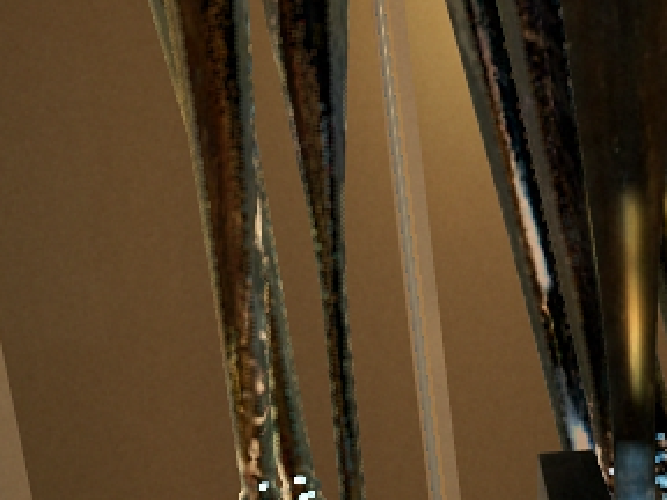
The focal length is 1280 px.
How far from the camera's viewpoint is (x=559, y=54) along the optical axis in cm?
16.8

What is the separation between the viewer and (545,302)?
176 millimetres

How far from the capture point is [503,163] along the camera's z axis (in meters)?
0.174

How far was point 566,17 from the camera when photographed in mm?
166

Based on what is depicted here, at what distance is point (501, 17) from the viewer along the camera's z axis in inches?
6.69

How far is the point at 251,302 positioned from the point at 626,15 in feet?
0.221

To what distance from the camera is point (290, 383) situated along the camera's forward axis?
192mm

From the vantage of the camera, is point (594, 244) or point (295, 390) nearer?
point (594, 244)

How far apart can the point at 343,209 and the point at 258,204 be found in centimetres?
1.4

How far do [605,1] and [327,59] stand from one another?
0.044 m

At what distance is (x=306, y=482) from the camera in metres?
0.194

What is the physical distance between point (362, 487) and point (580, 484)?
0.054 metres

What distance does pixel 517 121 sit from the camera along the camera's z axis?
0.568 feet

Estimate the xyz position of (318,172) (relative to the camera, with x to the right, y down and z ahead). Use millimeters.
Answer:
(-2, -12, 192)

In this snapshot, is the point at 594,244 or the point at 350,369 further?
the point at 350,369

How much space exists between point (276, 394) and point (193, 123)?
42 mm

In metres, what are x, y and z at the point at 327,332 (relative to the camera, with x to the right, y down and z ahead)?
(-0.001, 0.013, 0.196)

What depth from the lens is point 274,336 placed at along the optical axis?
191 mm

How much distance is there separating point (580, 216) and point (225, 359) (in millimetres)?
57

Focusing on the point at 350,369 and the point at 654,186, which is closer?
the point at 654,186

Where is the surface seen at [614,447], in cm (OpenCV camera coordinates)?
(3.8, 2.7, 17.1)
